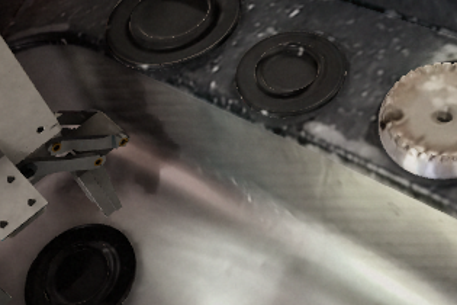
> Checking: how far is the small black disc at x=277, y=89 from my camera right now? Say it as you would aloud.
Three hundred sixty-six millimetres.
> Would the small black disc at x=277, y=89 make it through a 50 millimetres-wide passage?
No.
